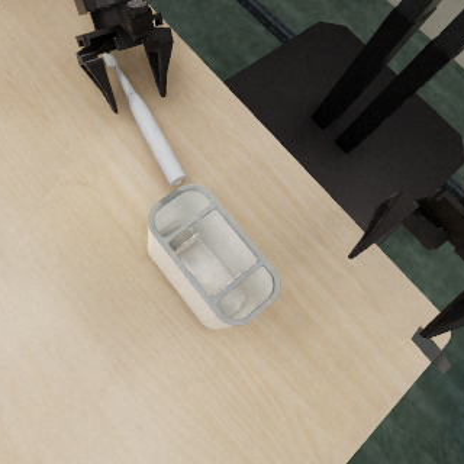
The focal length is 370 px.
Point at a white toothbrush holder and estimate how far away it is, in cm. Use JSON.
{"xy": [239, 290], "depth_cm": 47.2}
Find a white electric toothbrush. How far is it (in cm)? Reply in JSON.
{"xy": [161, 150], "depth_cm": 49.6}
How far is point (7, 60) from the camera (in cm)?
53.7
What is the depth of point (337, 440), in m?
0.434
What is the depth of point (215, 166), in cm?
52.5
